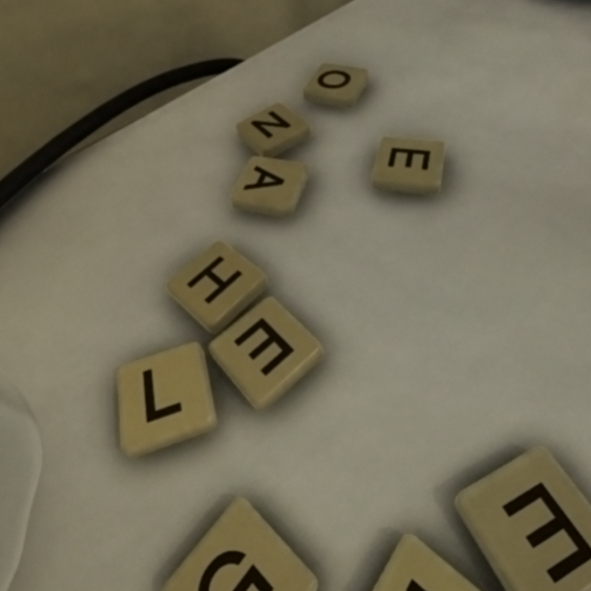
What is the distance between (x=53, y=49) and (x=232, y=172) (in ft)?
0.395

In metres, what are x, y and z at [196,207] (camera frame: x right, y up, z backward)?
(-0.030, 0.028, -0.137)

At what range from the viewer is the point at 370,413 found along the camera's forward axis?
0.331 feet

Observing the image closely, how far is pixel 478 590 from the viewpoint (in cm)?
8.1

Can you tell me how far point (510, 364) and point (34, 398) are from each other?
104 mm

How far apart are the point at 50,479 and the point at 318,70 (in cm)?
14.3

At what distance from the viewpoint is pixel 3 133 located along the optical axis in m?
0.201

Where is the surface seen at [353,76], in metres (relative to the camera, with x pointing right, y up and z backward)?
(0.020, 0.079, -0.155)

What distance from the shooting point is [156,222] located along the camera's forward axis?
0.136 m

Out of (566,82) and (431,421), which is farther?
(566,82)

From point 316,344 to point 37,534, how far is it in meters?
0.063

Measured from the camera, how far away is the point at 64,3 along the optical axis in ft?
0.586

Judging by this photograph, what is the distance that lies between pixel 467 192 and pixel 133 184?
101 mm

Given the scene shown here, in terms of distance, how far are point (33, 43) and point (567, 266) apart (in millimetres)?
215

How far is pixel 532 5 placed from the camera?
0.174 metres

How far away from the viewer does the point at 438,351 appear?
106 mm

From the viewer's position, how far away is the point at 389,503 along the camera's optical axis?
3.65 inches

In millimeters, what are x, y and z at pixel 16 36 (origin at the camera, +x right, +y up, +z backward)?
(-117, 109, -177)

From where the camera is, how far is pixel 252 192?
0.428 feet
